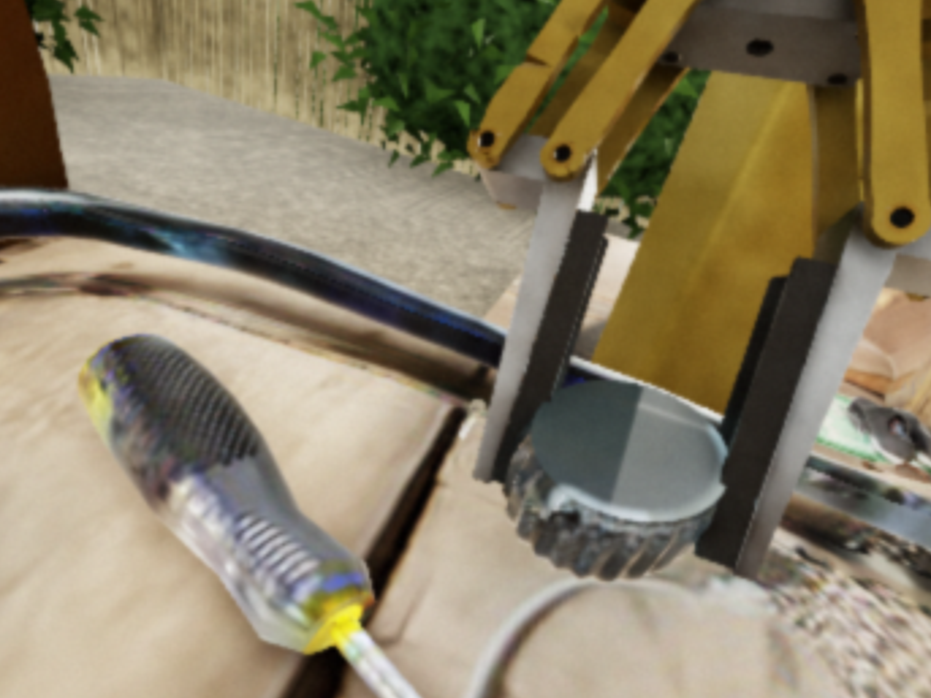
Q1. Before I pick it up, is the dark grey blade cap at (601, 490) wider than 70 millimetres?
(A) No
(B) Yes
A1. (A) No

Q2. How far into the scene is the screwdriver at (223, 476), counting from the camera?
(A) 131 millimetres
(B) 61 millimetres
A2. (A) 131 millimetres

Q3. How far do you reckon the dark grey blade cap at (601, 490) is from the screwdriver at (223, 476)?
(A) 44 millimetres
(B) 89 millimetres
A3. (B) 89 millimetres

Q4. Tell me how far into the scene the dark grey blade cap at (601, 490) sits, measured from the camera.
(A) 109 millimetres
(B) 200 millimetres
A4. (A) 109 millimetres

